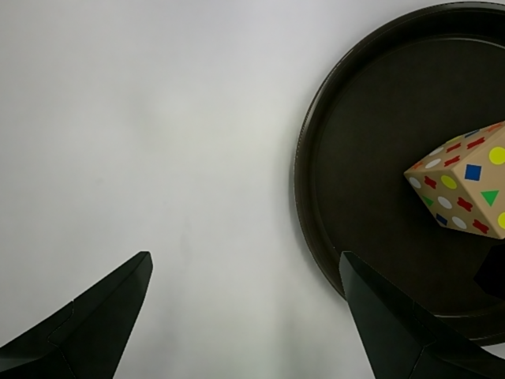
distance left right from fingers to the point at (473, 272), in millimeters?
192 mm right
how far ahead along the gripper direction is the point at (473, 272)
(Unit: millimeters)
75 mm
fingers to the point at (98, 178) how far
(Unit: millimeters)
171 mm
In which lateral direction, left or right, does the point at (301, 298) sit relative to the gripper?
Right
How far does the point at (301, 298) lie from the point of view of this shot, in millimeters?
228 mm
